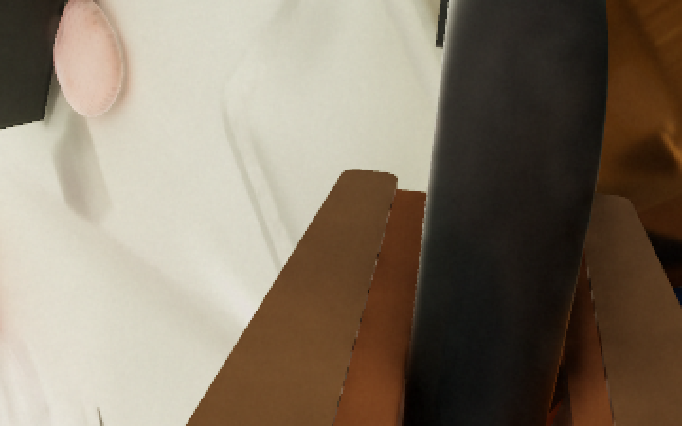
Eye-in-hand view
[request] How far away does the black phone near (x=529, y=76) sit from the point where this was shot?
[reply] 3.5 centimeters
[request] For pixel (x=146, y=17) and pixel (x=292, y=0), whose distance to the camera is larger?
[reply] pixel (x=146, y=17)
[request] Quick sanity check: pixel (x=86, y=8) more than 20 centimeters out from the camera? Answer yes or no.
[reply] yes
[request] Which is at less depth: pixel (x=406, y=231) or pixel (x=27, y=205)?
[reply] pixel (x=406, y=231)
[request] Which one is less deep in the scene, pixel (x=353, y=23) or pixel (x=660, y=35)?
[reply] pixel (x=353, y=23)
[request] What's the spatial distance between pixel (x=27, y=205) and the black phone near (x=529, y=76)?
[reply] 48.2 centimeters
